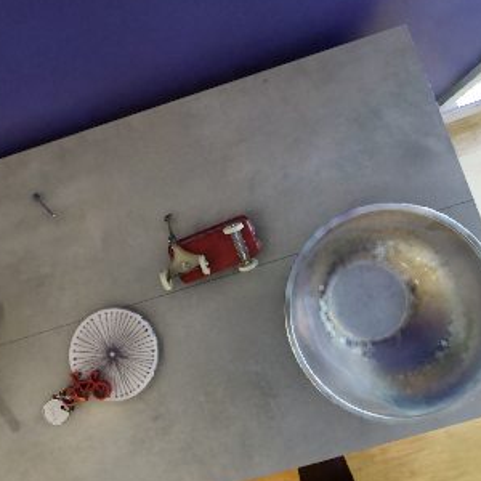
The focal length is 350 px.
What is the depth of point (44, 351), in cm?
41.2
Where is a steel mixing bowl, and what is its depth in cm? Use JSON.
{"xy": [417, 305], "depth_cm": 37.9}
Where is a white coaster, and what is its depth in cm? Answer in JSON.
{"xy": [135, 361], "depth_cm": 39.4}
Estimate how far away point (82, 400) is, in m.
0.39
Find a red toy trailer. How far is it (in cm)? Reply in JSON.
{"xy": [206, 246], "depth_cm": 37.8}
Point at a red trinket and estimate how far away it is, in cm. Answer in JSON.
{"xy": [71, 395], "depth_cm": 38.9}
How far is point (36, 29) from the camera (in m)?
0.29
